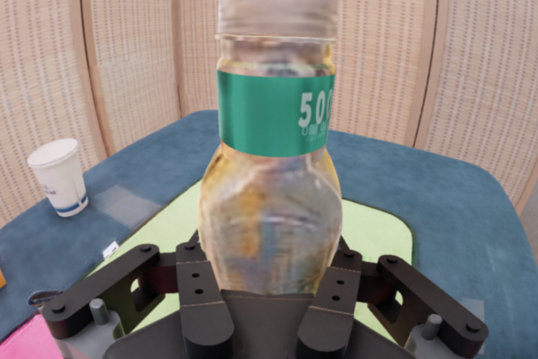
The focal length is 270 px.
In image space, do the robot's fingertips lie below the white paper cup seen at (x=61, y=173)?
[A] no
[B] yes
B

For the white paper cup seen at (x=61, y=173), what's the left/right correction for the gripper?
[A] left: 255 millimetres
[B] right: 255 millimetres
A

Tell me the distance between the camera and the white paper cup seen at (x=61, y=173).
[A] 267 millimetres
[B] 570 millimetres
A

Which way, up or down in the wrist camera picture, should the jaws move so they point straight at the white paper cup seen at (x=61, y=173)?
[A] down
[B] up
B

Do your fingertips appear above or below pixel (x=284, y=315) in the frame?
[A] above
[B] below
A

